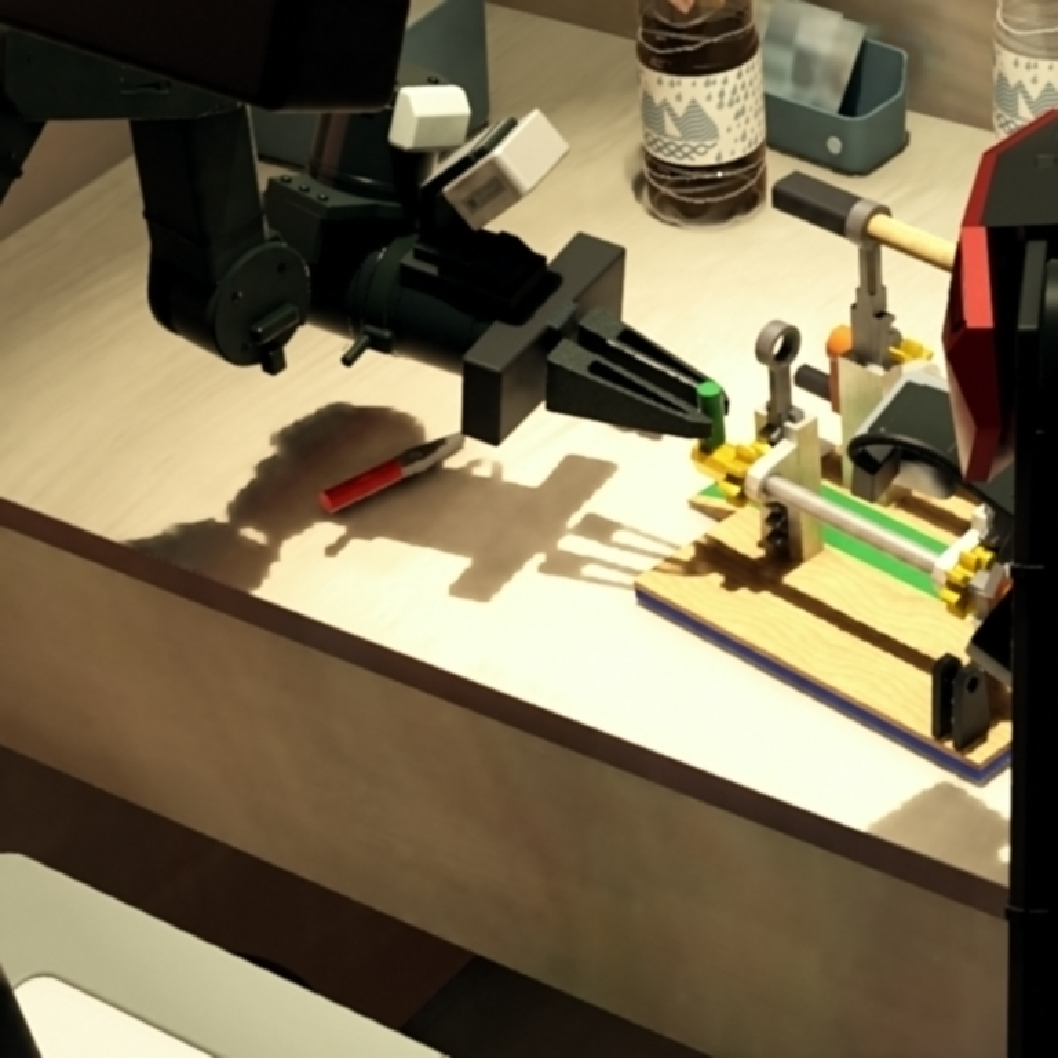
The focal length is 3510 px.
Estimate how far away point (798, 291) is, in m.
1.77
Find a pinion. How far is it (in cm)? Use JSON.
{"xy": [719, 460], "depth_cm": 152.7}
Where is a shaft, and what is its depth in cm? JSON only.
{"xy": [795, 500], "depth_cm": 150.5}
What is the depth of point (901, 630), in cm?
151.3
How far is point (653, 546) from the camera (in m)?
1.60
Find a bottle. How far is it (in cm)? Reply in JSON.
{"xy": [681, 156], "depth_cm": 179.8}
